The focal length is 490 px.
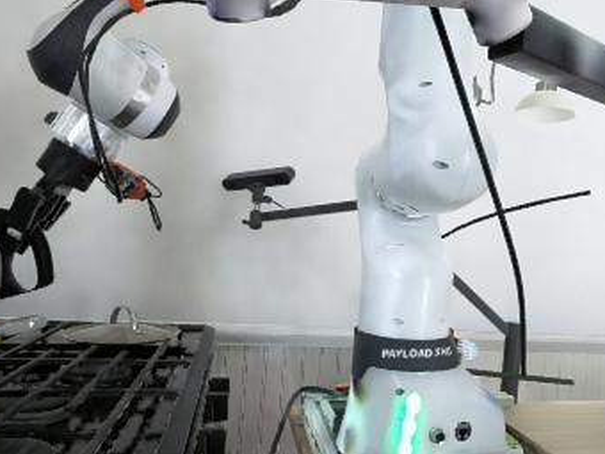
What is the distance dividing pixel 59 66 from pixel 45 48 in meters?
0.023

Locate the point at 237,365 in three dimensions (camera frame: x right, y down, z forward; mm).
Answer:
(-138, 329, 1169)

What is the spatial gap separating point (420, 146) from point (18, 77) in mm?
996

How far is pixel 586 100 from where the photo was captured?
127.4 cm

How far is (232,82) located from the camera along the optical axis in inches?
46.83

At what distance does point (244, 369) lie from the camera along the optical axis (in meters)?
1.171

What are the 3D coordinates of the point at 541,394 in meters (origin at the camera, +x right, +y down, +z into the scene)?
(0.662, 0.461, 1.238)

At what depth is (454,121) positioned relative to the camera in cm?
46.4

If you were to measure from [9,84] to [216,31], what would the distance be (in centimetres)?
43.6

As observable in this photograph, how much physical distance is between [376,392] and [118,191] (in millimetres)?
348

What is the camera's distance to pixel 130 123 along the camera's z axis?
710mm

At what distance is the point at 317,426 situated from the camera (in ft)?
2.190

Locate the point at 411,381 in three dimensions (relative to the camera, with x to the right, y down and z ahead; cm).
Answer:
(12.4, 17.1, 51.6)

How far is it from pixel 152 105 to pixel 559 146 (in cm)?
105.9

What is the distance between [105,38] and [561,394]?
4.298 ft

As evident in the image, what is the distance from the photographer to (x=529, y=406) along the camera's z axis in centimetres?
89.0

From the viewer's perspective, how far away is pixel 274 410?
3.853ft

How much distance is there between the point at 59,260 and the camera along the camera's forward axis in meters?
1.148
